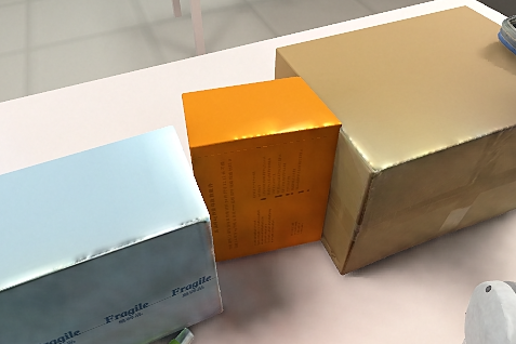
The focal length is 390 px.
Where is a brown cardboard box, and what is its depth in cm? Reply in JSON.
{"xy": [446, 139], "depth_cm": 49.7}
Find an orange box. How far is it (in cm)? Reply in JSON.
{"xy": [242, 203], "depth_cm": 58.7}
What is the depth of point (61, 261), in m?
0.40
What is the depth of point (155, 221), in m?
0.43
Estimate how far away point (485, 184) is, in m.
0.61
